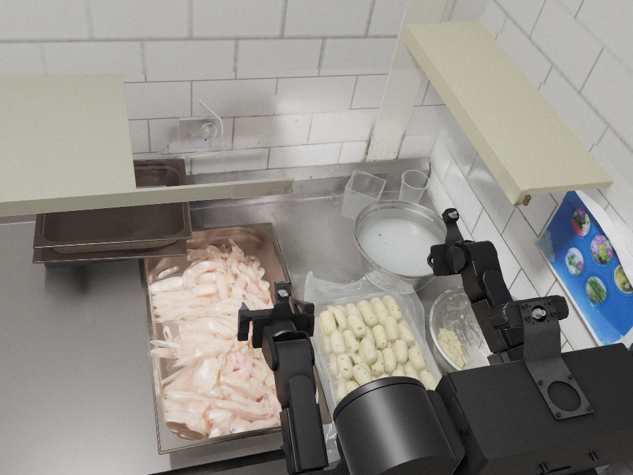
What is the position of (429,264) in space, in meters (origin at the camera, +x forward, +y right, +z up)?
(1.410, 0.253, -0.061)

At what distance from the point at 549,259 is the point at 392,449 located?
2.636ft

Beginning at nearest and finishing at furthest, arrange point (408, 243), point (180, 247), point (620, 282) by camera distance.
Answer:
1. point (620, 282)
2. point (180, 247)
3. point (408, 243)

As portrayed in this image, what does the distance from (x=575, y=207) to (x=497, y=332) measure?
30.0 cm

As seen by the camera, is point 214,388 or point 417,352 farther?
point 417,352

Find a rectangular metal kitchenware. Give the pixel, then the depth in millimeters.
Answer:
[41, 257], 1345 millimeters

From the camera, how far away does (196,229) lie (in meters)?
1.470

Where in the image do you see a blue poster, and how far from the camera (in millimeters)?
(600, 290), 1207 millimeters

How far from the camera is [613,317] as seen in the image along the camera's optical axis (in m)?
1.182

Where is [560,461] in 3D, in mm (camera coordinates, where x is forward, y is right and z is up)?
(759, 293, -269)

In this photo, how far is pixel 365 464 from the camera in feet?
2.259

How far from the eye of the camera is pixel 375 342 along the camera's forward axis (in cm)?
139.1

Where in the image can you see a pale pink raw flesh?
(209, 368)

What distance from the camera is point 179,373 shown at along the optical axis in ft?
4.023

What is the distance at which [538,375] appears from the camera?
76.3cm

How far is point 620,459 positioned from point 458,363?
2.008 feet

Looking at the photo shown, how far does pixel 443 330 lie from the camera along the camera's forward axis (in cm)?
143.6

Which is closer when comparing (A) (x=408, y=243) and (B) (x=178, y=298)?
(B) (x=178, y=298)

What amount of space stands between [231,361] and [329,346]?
0.255 metres

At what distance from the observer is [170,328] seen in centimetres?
132.9
